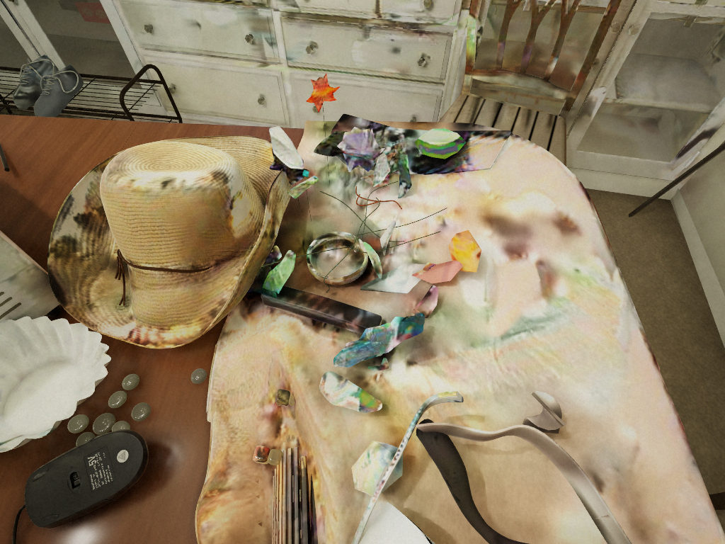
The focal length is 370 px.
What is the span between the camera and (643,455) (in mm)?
372

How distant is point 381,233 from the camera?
53.8cm

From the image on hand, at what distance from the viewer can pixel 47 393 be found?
40.7cm

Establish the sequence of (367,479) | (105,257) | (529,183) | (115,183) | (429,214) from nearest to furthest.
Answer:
(367,479) < (115,183) < (105,257) < (429,214) < (529,183)

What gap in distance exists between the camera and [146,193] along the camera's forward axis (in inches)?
15.14

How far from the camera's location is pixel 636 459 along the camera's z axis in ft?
1.216

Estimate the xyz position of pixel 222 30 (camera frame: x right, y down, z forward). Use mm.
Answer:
(-563, -970, 1508)

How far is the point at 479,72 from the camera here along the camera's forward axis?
132.4cm

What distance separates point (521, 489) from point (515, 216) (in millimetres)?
361

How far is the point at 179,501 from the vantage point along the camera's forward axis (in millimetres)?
353

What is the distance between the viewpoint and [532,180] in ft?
1.978

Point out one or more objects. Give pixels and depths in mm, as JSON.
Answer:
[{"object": "straw hat", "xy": [161, 268], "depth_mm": 405}, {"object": "artificial flowers", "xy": [349, 145], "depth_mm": 525}, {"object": "chair", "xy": [551, 132], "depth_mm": 1237}, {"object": "drawer", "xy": [241, 28], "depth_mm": 1487}]

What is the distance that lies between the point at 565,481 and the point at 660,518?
0.084m

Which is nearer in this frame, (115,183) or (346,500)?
(346,500)

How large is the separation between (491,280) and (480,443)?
0.668ft

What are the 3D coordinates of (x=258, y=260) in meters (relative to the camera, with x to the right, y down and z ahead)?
(-0.121, -0.014, 0.434)

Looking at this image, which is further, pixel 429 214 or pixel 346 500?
pixel 429 214

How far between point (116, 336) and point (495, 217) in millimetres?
510
